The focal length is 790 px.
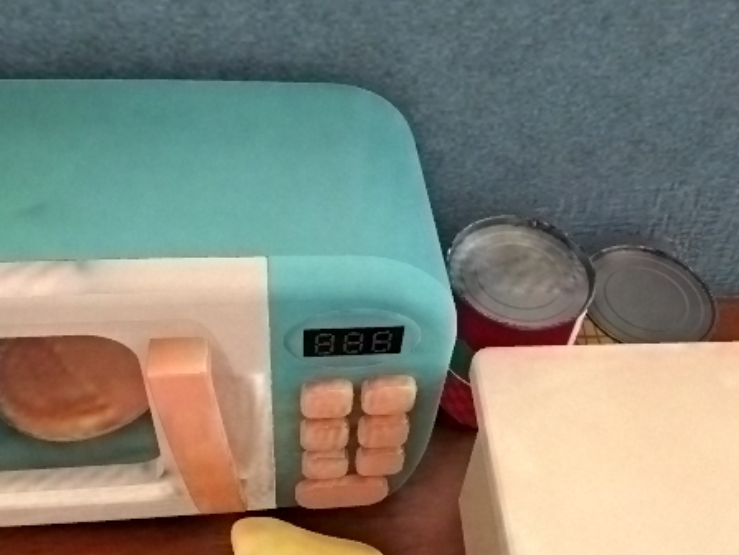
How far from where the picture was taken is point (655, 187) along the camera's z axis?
0.367 meters

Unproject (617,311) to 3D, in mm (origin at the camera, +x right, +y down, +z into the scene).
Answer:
(113, 15, 355)

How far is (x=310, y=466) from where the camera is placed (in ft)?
0.982

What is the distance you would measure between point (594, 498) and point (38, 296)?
17.3 centimetres

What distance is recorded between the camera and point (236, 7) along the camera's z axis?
284 millimetres

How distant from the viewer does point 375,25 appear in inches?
11.53

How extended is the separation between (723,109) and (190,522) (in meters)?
0.287

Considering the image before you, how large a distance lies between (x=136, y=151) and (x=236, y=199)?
0.132 feet

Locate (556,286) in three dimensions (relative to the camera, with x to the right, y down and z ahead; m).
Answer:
(0.079, 0.003, 0.329)

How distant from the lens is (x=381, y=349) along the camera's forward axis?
25.3 centimetres

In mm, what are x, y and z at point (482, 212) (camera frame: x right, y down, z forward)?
(54, -32, 372)

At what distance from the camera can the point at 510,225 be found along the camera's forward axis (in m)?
0.351

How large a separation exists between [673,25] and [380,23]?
115 mm

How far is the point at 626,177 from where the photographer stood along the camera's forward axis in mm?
361

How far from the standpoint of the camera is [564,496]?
0.240m

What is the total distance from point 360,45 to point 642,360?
0.156 m

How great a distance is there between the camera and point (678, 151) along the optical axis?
0.351 metres
